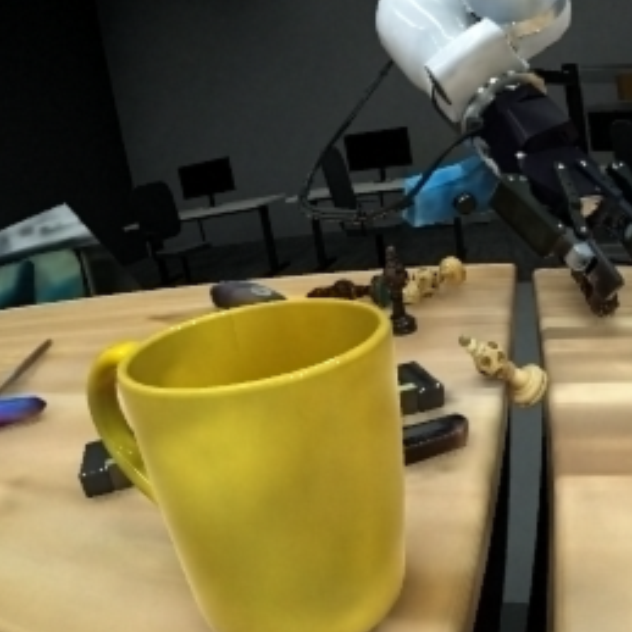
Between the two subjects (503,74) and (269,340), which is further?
(503,74)

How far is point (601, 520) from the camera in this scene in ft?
0.689

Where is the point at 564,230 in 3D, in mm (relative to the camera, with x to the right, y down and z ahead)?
(163, -59, 354)

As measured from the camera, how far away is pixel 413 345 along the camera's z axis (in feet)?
1.439

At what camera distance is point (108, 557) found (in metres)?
0.234

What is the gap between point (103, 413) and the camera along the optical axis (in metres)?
0.218

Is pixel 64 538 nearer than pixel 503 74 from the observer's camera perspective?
Yes

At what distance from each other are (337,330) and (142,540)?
137 mm

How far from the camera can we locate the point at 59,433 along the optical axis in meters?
0.379

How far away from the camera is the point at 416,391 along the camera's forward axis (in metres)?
0.325

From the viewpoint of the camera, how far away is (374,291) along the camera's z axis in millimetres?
535

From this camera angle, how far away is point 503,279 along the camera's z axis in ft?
1.921

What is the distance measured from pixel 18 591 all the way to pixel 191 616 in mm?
90

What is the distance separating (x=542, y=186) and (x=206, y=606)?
1.135 feet

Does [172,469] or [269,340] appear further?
[269,340]

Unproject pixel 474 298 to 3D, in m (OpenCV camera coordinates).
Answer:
(0.150, -0.018, 0.533)

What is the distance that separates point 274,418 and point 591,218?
362mm
